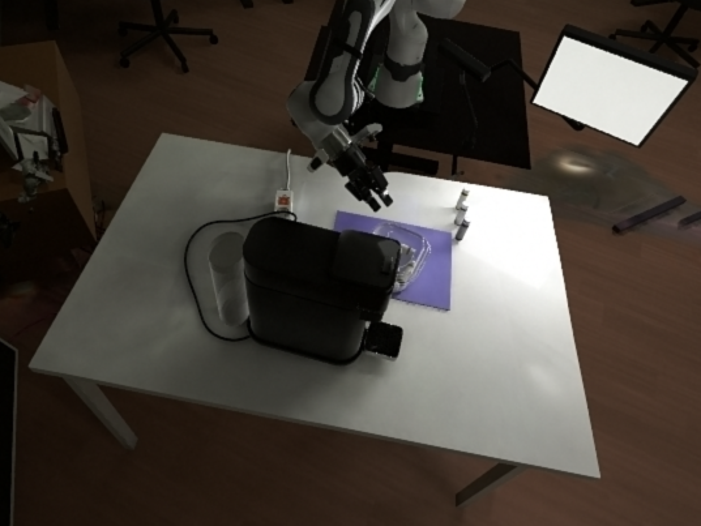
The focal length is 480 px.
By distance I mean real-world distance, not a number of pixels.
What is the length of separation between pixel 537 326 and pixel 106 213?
193.3cm

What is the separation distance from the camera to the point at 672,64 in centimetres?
122.5

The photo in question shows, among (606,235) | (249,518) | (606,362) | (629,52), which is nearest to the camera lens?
(629,52)

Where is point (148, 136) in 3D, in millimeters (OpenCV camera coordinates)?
(-1095, -683, 2535)

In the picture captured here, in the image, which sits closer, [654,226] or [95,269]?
[95,269]

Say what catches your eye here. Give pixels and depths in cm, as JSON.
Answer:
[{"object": "black coffee machine", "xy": [307, 291], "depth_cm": 86.7}]

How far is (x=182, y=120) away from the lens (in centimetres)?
263.8

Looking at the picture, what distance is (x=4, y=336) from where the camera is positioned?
5.867ft

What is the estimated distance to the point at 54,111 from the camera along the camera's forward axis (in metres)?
1.712

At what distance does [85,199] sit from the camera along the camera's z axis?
6.117 feet

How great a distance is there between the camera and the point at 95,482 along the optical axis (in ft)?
5.010

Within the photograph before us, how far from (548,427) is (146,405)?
134.5 cm

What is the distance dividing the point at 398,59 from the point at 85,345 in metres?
1.153

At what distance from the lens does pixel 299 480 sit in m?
1.600

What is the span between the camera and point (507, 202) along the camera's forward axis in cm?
145.9

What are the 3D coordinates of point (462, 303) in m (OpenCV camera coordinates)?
(0.281, 0.102, 1.214)

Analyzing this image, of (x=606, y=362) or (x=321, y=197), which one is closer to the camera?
(x=321, y=197)

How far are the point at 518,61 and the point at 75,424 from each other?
215.8 cm
